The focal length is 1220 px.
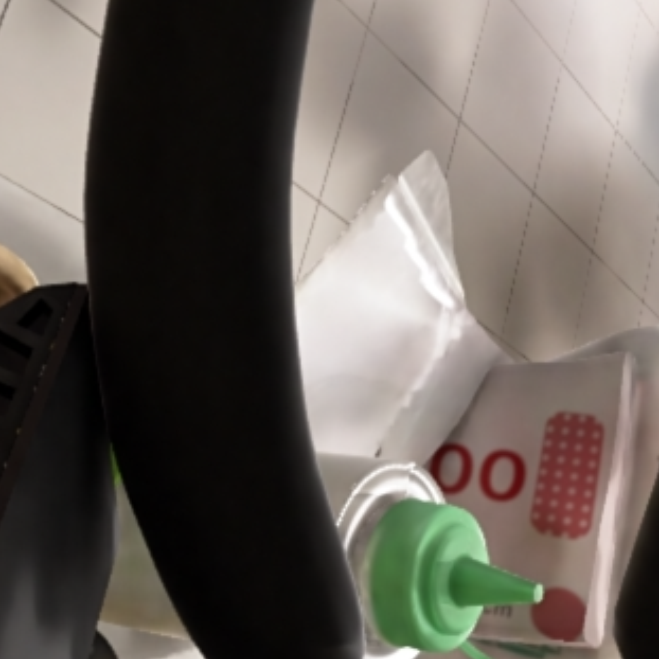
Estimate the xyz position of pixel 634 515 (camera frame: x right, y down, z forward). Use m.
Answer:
(0.125, 0.076, 0.501)

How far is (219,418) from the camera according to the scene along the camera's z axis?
0.094m

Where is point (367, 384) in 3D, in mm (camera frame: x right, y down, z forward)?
(14, 21, 460)

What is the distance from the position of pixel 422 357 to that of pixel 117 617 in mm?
149

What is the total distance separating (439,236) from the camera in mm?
472

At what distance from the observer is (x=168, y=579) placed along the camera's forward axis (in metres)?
0.099

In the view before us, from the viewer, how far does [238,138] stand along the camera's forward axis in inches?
3.60

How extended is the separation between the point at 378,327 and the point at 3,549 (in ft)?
1.252

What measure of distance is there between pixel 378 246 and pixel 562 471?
0.127 metres

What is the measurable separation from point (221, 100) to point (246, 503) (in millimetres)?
31

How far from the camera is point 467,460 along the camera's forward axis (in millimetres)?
510

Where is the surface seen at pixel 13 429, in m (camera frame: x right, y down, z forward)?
(-0.021, 0.007, 0.083)

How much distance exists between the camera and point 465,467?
0.510 m

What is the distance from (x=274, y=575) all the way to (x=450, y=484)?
1.377ft

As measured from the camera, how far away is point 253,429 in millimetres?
95

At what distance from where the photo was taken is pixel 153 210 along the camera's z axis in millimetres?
92

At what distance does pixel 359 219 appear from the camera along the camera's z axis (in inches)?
17.14
